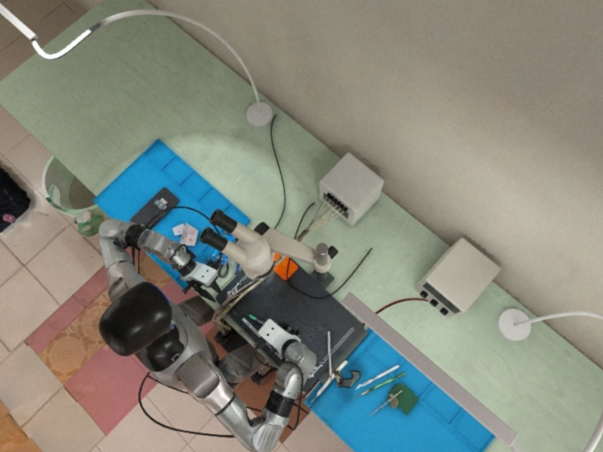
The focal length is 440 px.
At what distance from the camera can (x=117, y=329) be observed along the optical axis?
2.624ft

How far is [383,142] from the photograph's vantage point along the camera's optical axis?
1.19 metres

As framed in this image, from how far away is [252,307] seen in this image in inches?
50.76

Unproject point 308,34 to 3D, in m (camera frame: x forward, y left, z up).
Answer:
(1.060, -0.016, 0.463)

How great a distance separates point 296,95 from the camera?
1370mm

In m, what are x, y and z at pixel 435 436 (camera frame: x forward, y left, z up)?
(1.182, -0.360, -0.565)

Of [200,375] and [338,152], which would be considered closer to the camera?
[200,375]

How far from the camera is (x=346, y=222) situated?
1.38 metres

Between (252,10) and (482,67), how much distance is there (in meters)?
0.68

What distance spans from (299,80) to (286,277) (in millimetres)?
583

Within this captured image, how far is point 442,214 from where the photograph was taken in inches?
49.28

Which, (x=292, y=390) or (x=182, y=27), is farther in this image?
(x=182, y=27)

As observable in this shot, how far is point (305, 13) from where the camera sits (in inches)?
39.41

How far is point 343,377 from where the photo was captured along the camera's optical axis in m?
1.24

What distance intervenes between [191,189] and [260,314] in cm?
47.4

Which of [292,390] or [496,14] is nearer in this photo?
[496,14]

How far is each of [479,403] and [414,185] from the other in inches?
29.09
